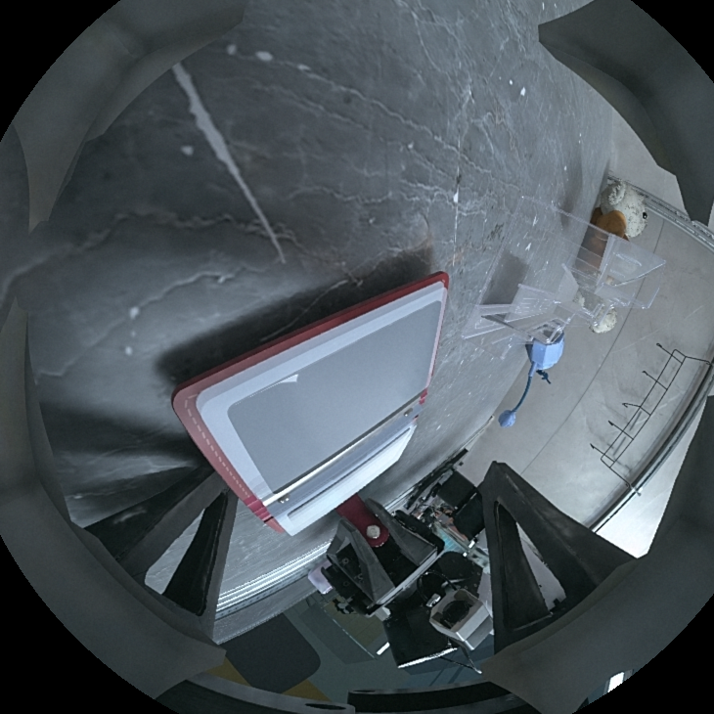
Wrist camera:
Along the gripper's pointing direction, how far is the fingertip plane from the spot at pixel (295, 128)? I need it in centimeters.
Approx. 0.5 centimeters
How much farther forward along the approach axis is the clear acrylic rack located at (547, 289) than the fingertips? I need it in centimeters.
Approx. 8.6 centimeters
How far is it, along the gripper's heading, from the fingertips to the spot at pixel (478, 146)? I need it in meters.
Approx. 0.062 meters
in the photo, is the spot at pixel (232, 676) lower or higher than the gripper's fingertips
Lower
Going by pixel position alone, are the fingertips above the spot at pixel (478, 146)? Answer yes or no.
No
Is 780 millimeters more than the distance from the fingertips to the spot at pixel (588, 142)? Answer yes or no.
Yes
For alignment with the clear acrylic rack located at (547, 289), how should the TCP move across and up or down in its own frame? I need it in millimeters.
104 millimeters to the right, 47 millimeters up
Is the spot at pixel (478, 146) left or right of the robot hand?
Right
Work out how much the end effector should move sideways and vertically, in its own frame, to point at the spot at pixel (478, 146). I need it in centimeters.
4.7 centimeters to the right, 11.6 centimeters up
